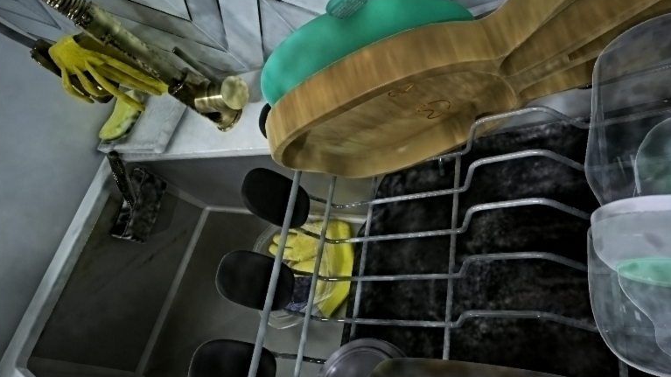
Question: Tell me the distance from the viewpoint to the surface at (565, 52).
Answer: Approx. 20.8 cm

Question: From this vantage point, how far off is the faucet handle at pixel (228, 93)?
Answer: Approx. 57.6 cm

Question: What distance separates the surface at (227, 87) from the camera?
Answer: Approx. 57.4 cm

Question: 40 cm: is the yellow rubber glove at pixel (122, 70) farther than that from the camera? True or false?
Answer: True

